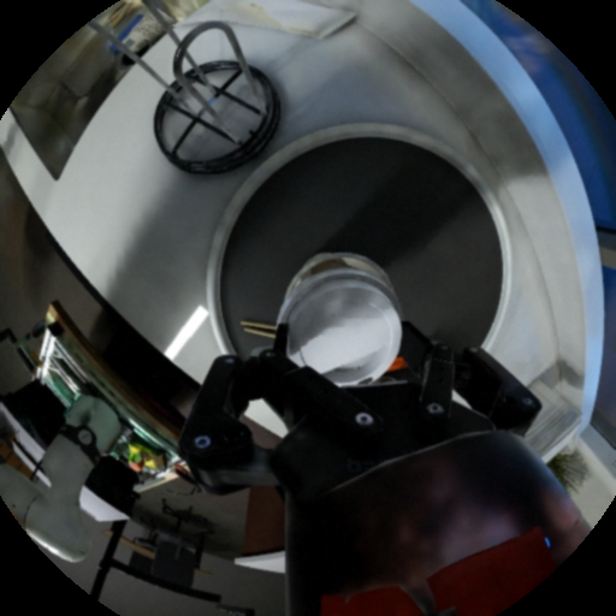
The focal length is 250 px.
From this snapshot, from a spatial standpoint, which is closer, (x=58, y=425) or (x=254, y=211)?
(x=254, y=211)

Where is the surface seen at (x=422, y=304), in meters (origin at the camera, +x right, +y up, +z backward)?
(0.158, 0.004, -0.318)

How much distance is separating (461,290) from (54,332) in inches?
33.14

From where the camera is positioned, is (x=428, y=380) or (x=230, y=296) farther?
(x=230, y=296)

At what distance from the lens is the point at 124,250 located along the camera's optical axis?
290 millimetres

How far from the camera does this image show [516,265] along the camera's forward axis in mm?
322

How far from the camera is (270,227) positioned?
0.28 meters

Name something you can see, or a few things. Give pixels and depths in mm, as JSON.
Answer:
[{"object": "wire holder", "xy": [195, 117], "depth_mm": 202}, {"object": "clear towel holder", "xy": [549, 385], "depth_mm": 378}]

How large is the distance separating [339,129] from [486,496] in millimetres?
306

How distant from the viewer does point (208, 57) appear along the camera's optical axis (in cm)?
19.8

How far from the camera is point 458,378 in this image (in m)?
0.12

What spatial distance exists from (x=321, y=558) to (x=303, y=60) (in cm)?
41.4

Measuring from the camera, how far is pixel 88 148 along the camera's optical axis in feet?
0.73

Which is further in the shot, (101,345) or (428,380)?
(101,345)

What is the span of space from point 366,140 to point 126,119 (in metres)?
0.34

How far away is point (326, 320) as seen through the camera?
0.15m

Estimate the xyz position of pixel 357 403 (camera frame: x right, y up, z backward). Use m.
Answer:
(0.017, -0.032, -0.077)

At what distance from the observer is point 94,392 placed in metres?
0.42
